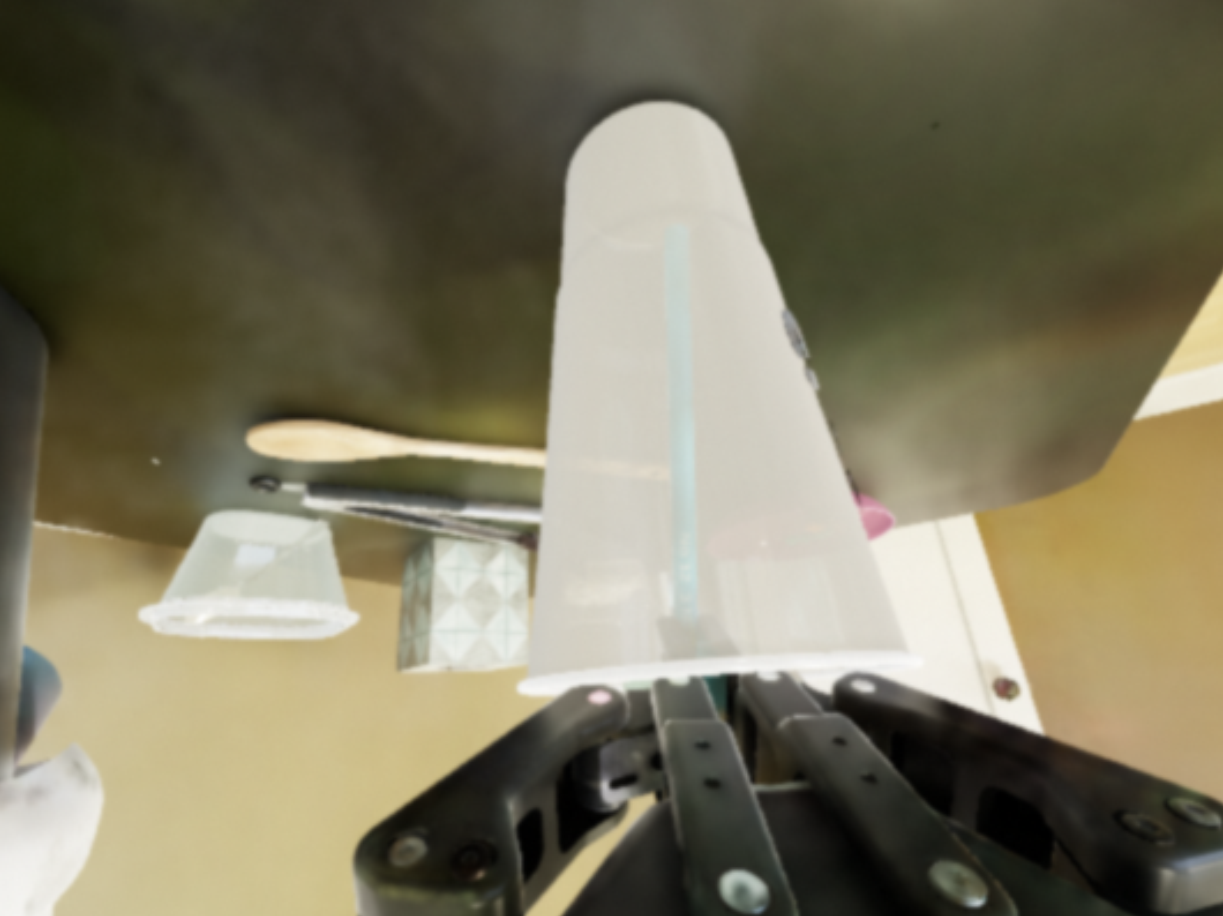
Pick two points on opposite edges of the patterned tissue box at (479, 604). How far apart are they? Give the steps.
Physical size ≈ 14.3 cm
Edges: (402, 604), (527, 604)
Size in the image = 527 - 402 = 125 px
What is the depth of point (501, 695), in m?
0.944
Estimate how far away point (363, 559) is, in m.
0.651
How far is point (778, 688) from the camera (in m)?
0.116
